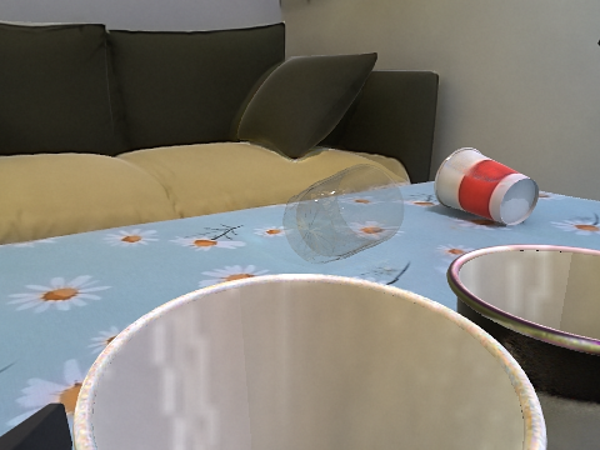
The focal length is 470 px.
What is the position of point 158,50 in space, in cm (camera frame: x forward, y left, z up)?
(129.5, 39.9, 49.0)

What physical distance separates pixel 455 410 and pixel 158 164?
1.02 meters

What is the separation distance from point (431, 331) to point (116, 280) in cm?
31.6

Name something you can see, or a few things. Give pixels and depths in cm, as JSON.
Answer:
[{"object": "clear tumbler", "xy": [330, 211], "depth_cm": 38.4}, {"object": "white paper cup", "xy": [488, 191], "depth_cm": 53.1}]

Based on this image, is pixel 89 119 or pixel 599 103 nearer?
pixel 599 103

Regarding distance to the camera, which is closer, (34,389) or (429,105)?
(34,389)

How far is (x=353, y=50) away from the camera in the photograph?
1421 mm

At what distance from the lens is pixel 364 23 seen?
1.37 metres

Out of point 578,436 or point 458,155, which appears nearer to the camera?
point 578,436

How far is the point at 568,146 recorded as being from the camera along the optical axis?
0.97 metres

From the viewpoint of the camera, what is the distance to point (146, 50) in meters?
1.29

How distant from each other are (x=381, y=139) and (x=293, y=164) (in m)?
0.26

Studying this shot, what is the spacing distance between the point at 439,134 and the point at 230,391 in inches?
46.51

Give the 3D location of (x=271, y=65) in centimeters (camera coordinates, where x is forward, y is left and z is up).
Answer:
(145.7, 8.9, 49.4)

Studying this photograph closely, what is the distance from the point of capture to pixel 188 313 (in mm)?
110

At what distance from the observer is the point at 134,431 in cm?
9.4

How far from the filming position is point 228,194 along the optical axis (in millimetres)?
939

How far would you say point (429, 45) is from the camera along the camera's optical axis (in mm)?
1197
